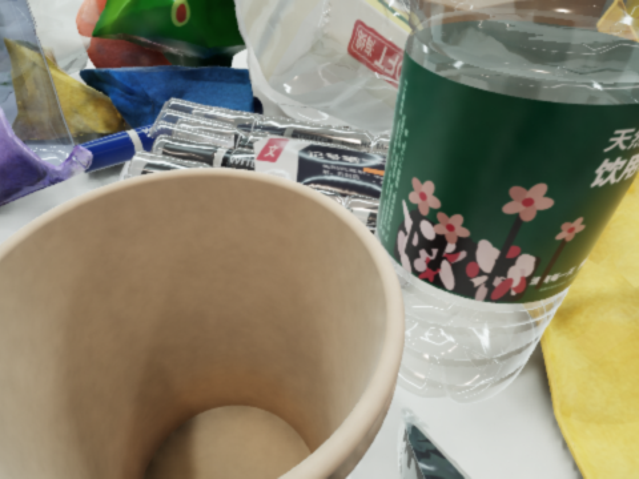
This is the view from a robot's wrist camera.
- which farther the spot at pixel (605, 373) or the spot at pixel (132, 374): the spot at pixel (605, 373)
- viewer distance to the spot at pixel (541, 189): 4.0 inches
- lens-to-spot at pixel (474, 123) distance: 3.8 inches
- measured depth of the spot at pixel (558, 168): 3.8 inches
- the spot at pixel (562, 140) distance to camera: 3.7 inches
